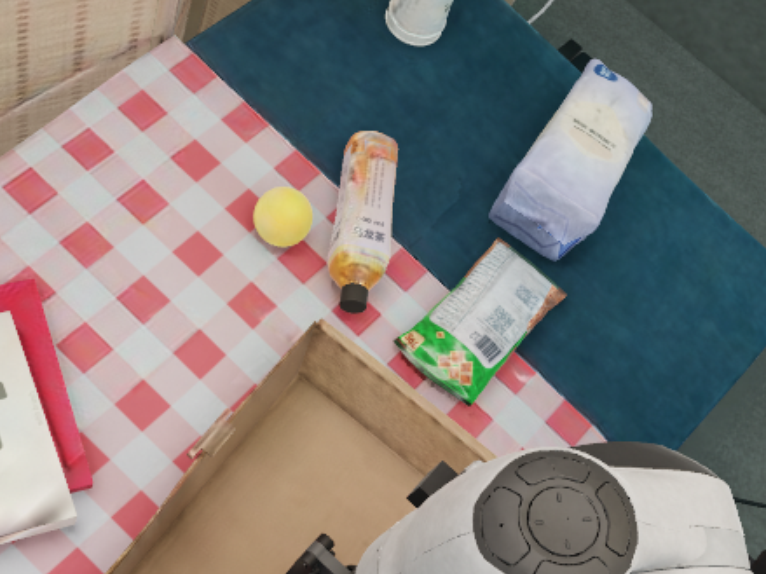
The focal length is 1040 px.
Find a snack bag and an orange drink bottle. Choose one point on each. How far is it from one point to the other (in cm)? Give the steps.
Snack bag: pixel (480, 339), depth ≈ 108.4 cm
Orange drink bottle: pixel (353, 229), depth ≈ 107.7 cm
Offset across the image ≈ 17.5 cm
Depth offset = 108.4 - 107.7 = 0.7 cm
Distance = √(offset across the image² + depth offset²) = √(17.5² + 0.7²) = 17.5 cm
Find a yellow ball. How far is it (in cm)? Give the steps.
Position in the image: (273, 217)
Edge pixels: (253, 216), (312, 216)
Span in the image = 312 - 253 = 59 px
Physical span ≈ 6.1 cm
Distance = focal length × physical span / span in the image = 1040 × 6.1 / 59 = 107.5 cm
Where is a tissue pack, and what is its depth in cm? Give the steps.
Position in the image: (567, 205)
Edge pixels: (525, 242), (634, 85)
Span in the image = √((634 - 525)² + (242 - 85)²) = 191 px
Physical span ≈ 21.5 cm
Distance = focal length × physical span / span in the image = 1040 × 21.5 / 191 = 117.1 cm
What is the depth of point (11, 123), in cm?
128.5
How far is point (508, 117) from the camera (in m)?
1.25
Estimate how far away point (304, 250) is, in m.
1.12
